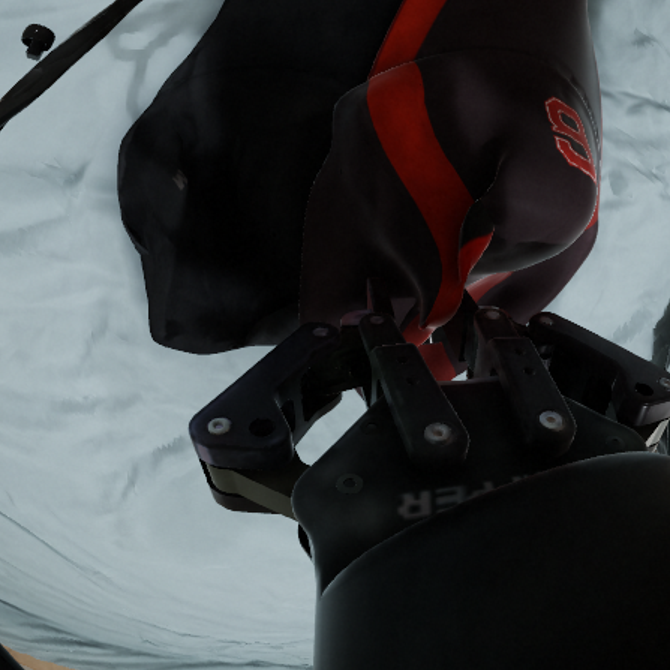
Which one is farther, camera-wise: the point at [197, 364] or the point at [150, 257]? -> the point at [197, 364]
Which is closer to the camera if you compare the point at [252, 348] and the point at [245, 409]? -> the point at [245, 409]
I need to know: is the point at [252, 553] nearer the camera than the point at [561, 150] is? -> no
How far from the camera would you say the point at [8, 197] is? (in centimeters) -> 19.9 centimeters
